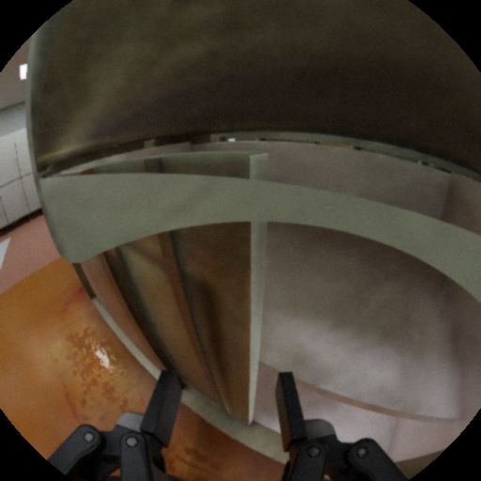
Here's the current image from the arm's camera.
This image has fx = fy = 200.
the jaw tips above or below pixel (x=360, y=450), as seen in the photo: above
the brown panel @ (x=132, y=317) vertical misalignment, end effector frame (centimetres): down: 8.8
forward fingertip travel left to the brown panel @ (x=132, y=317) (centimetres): 16.6
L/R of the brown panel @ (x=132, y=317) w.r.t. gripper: left
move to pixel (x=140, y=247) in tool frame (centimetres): left: 8.9, then up: 4.5, then forward: 10.3
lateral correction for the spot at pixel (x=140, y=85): left
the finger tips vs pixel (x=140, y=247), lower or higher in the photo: lower
